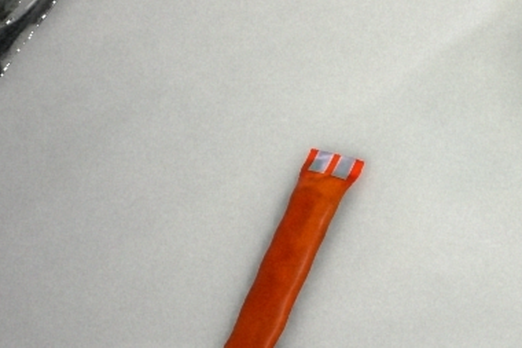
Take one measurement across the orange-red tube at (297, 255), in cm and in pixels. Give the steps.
Actual span: about 2.2 cm
Edges: (270, 243), (312, 263)
Span in pixels = sqrt((312 - 270)^2 + (263 - 243)^2) = 47 px
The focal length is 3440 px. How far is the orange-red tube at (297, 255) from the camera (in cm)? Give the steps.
Depth = focal length * actual span / span in pixels = 3440 * 2.2 / 47 = 161.0 cm
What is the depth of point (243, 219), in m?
1.579
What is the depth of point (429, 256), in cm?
156.4
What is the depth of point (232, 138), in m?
1.609
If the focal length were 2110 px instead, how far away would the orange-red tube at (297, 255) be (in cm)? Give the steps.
Depth = focal length * actual span / span in pixels = 2110 * 2.2 / 47 = 98.8 cm
